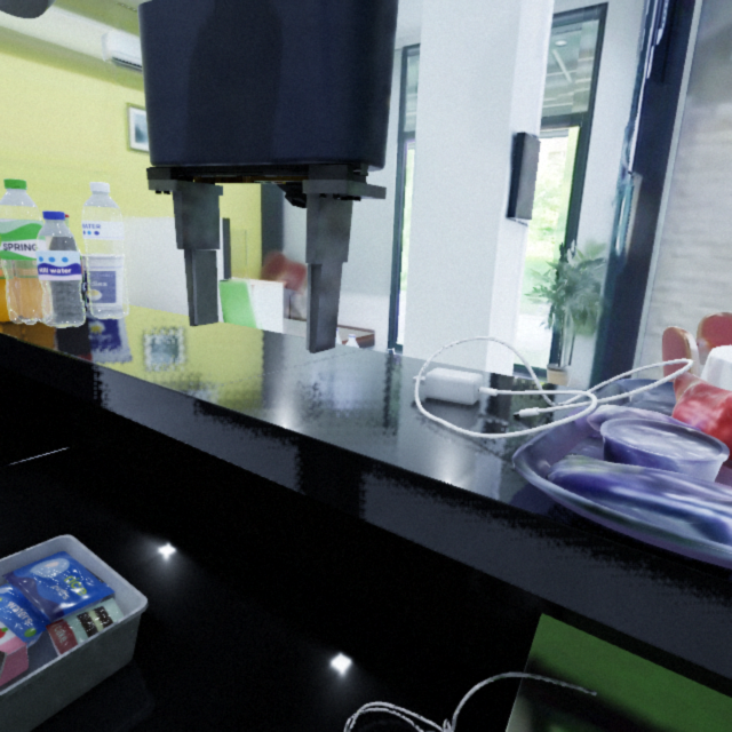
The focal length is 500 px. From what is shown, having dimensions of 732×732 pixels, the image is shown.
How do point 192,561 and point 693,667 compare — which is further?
point 192,561

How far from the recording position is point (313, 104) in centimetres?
23.1

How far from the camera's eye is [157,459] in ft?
3.572

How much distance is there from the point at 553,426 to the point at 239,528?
731 mm

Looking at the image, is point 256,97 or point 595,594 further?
point 595,594

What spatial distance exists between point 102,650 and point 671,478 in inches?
26.54

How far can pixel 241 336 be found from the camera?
81.2cm

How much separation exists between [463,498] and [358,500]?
0.093 m

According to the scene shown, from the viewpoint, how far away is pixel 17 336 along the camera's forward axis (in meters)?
0.747

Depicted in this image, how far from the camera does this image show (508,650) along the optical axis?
653 millimetres

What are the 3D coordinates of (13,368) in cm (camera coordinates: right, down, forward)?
(-53.7, 0.4, 76.6)

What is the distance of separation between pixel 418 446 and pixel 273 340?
1.465 feet

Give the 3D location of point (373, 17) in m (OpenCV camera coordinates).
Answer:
(0.003, -0.153, 0.221)

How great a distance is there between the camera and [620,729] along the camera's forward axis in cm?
41.2

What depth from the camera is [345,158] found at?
9.22 inches

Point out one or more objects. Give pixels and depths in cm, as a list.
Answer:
- light grey snack basket [48,691]: 58.3 cm
- small water bottle [66,288]: 81.4 cm
- white cord [572,686]: 43.3 cm
- white charging cable [587,411]: 39.8 cm
- blue snack packet [65,586]: 71.6 cm

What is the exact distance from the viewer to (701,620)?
264mm

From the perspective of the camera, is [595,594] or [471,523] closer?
[595,594]
